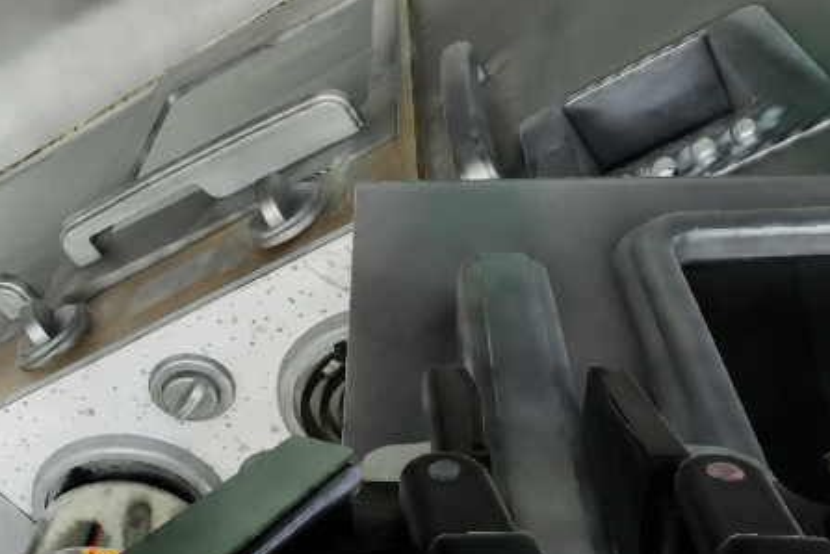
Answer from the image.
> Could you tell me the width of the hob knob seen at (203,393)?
Around 3.6 centimeters, I'd say.
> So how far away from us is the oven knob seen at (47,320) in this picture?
62.5 centimeters or so.
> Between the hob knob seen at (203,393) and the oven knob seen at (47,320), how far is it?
Around 13.6 centimeters.
